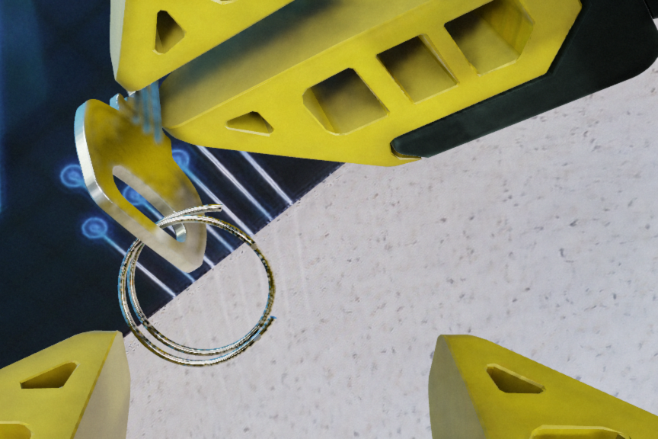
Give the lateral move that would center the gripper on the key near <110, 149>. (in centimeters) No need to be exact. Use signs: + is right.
-2

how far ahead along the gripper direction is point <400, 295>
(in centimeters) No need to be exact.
25

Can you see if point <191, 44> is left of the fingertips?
yes

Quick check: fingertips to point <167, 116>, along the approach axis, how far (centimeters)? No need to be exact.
4

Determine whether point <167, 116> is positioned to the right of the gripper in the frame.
no

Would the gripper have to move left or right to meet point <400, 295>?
right

